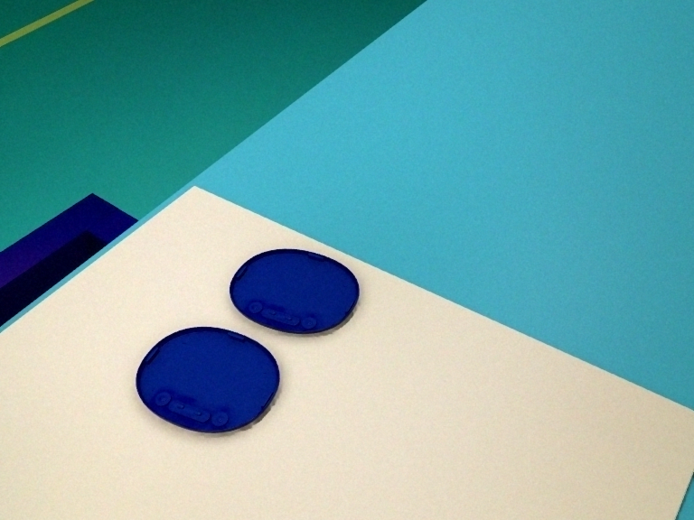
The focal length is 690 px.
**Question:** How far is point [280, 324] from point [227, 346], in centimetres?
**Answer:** About 3.4 centimetres.

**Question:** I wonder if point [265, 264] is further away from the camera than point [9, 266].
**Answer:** no

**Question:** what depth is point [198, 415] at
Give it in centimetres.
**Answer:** Depth: 36.4 centimetres.

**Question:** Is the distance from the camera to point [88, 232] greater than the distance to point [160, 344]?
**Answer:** yes

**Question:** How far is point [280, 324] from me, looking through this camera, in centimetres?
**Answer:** That's 40.8 centimetres.

